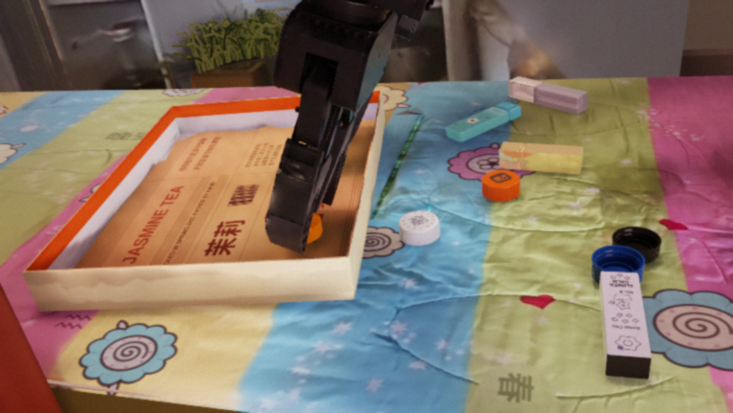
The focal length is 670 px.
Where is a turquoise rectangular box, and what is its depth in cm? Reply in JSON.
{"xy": [491, 116], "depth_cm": 65.0}
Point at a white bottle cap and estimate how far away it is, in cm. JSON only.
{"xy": [425, 223], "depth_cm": 49.3}
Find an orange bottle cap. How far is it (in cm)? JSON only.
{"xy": [499, 191], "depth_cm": 52.8}
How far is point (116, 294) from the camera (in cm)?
46.1
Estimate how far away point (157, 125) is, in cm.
67.8
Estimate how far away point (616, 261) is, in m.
0.443
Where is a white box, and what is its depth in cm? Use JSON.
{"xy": [620, 308], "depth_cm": 38.2}
